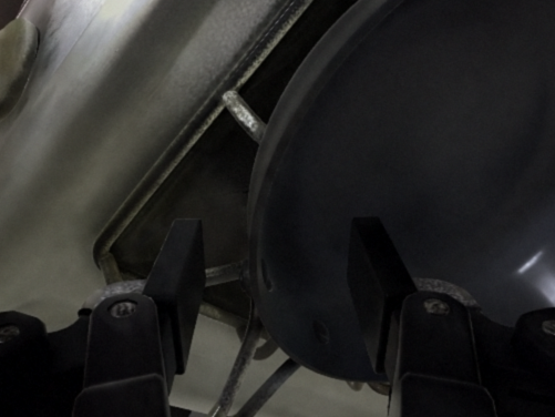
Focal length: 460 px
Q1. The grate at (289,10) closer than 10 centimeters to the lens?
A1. No.

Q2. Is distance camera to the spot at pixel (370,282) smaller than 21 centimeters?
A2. Yes.

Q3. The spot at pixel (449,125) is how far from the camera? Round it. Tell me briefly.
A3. The depth is 21 centimeters.

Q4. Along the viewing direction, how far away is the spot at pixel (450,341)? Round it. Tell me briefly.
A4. Around 8 centimeters.

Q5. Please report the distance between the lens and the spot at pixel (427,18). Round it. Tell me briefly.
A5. The spot at pixel (427,18) sits about 18 centimeters away.

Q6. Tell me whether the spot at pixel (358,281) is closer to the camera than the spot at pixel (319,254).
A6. Yes.

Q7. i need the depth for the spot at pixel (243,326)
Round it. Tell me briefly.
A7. I'd say 29 centimeters.

